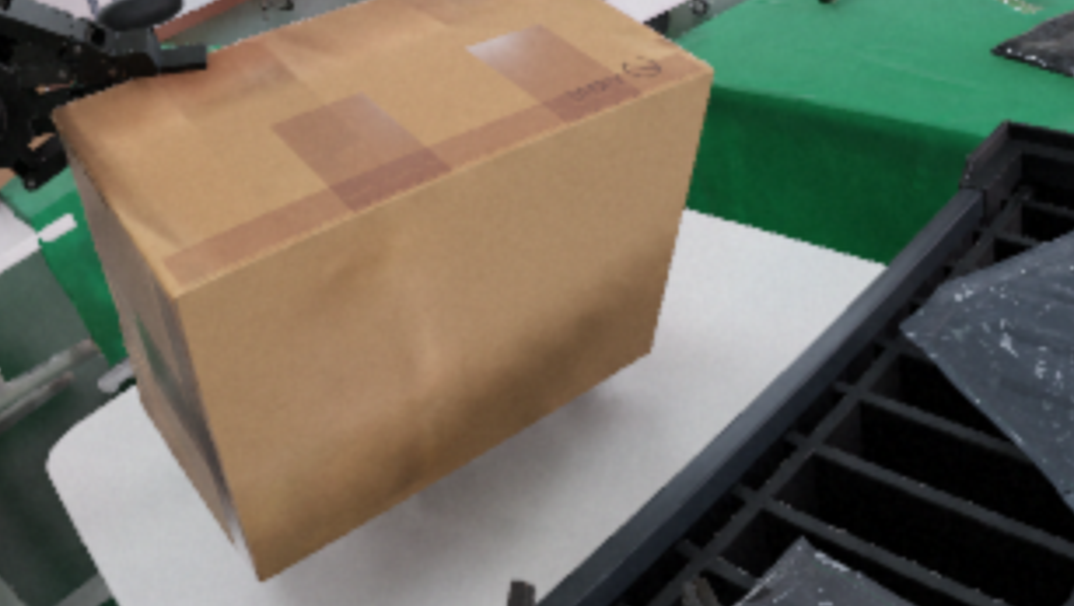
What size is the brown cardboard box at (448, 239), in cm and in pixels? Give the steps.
Physical span ≈ 33.2 cm
Edges: (129, 355), (695, 151)
Span in the image = √((695 - 129)² + (355 - 151)²) = 602 px
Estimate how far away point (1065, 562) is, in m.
0.326
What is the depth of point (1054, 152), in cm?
51.2
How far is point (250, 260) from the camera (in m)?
0.363
